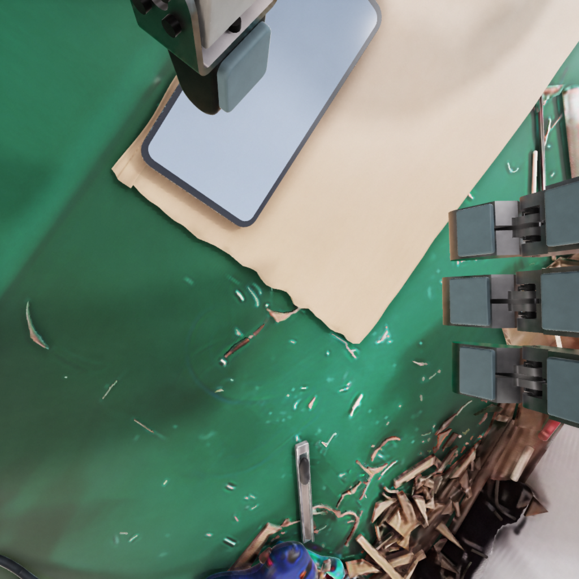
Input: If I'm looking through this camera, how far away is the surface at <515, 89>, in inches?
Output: 10.8 inches
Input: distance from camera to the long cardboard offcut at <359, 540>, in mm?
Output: 374 millimetres
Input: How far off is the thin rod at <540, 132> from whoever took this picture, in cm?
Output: 30.8 centimetres
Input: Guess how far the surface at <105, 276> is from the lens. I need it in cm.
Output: 19.8 centimetres
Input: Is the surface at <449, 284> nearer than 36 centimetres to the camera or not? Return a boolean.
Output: true
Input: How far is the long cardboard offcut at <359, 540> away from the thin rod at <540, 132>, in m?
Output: 0.451 metres
